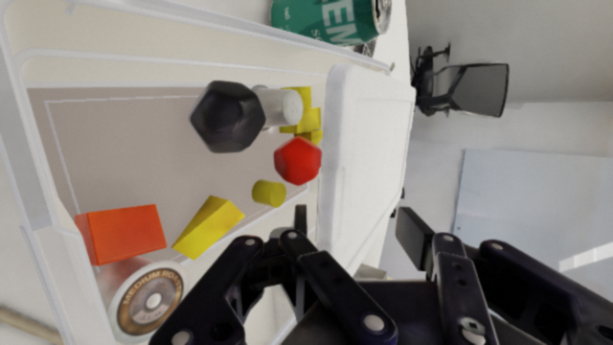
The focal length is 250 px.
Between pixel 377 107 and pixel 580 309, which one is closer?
pixel 580 309

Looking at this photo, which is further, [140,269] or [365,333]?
[140,269]

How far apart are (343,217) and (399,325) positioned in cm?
13.2

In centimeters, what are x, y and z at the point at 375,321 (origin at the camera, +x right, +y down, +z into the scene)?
(1.8, 3.8, 6.4)

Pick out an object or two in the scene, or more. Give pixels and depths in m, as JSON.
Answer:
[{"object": "red toy", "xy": [294, 161], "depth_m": 0.288}, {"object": "red block", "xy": [127, 231], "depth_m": 0.162}, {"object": "short yellow cylinder", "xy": [262, 194], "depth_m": 0.284}, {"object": "yellow wedge block", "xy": [191, 246], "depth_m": 0.230}, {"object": "white bin lid", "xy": [353, 212], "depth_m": 0.237}, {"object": "black toy", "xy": [220, 110], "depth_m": 0.190}]

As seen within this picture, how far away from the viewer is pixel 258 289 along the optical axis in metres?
0.111

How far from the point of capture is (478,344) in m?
0.061

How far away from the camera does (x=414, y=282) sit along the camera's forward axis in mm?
91

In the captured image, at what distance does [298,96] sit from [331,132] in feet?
0.384

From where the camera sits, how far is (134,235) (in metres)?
0.164

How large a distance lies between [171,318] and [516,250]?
5.19 inches

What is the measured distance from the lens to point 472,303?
7.3cm

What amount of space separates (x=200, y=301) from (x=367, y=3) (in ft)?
0.845

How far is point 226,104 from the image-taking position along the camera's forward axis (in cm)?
19.0

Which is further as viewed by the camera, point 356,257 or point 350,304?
point 356,257

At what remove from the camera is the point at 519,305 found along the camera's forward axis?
0.345ft

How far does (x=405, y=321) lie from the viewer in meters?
0.073

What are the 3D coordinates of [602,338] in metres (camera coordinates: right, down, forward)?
(0.078, 0.044, 0.067)
